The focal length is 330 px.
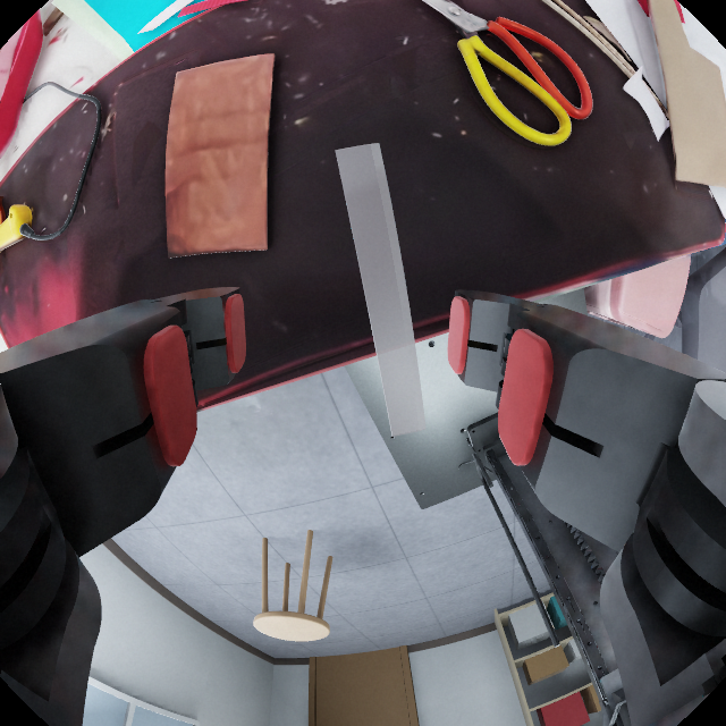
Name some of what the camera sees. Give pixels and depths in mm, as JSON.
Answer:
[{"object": "glue gun cord", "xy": [90, 154], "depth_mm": 153}, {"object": "scissors", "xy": [470, 42], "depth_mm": 139}, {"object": "translucent ruler", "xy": [395, 379], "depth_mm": 236}, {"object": "white paper offcut", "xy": [658, 136], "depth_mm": 159}]

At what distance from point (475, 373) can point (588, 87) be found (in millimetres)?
246

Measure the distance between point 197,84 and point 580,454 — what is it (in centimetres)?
27.3

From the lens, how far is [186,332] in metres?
0.113

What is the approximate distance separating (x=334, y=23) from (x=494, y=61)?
0.112 metres

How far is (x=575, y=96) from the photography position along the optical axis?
0.515 feet

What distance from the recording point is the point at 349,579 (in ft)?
5.187

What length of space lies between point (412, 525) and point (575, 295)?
1.239 m

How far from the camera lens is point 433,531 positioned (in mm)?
1433

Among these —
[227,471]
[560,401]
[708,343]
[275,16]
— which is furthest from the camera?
[227,471]

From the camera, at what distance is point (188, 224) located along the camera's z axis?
18.4 cm

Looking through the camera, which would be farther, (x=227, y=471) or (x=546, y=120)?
(x=227, y=471)

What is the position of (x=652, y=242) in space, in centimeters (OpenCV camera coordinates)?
(25.7, -10.7, 19.9)

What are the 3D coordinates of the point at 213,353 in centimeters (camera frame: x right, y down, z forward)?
(-6.1, -0.4, 12.6)

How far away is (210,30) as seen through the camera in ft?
0.425

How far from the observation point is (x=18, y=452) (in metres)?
0.033

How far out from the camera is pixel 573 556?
1.271 ft

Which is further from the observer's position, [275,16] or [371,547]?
[371,547]
